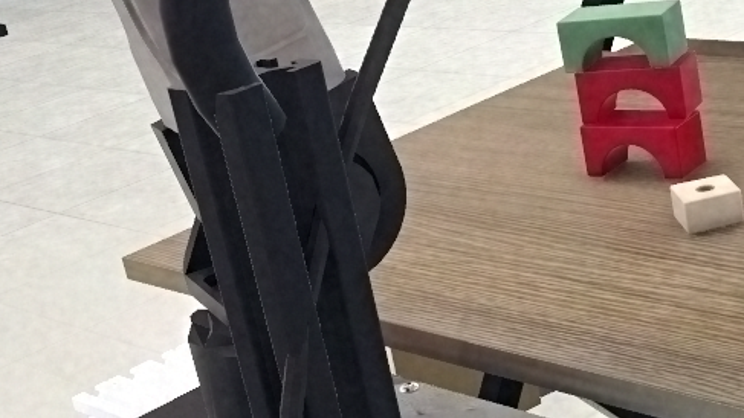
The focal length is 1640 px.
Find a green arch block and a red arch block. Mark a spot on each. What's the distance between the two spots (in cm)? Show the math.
Green arch block: at (593, 22), depth ≈ 87.4 cm
Red arch block: at (679, 138), depth ≈ 87.3 cm
Offset across the image ≈ 7.7 cm
Depth offset = 87.4 − 87.3 = 0.1 cm
Distance = √(offset across the image² + depth offset²) = √(7.7² + 0.1²) = 7.7 cm
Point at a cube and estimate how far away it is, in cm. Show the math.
Pixel: (715, 197)
Opposite edges: (673, 211), (740, 197)
Span in the image = √((740 − 673)² + (211 − 197)²) = 68 px
True span ≈ 3.6 cm
Depth = focal length × true span / span in the image = 1640 × 3.6 / 68 = 86.8 cm
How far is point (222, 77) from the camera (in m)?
0.272
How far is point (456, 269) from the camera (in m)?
0.816
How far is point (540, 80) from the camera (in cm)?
113.7
